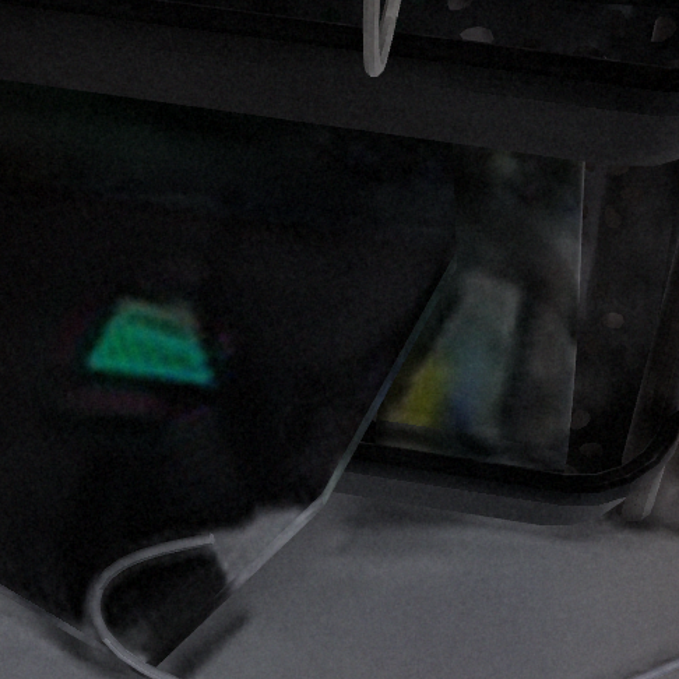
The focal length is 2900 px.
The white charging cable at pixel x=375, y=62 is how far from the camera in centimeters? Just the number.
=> 58.8
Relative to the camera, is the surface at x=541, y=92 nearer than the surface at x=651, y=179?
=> yes
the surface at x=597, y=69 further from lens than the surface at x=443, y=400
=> no
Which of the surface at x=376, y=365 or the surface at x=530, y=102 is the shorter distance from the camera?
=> surface at x=530, y=102
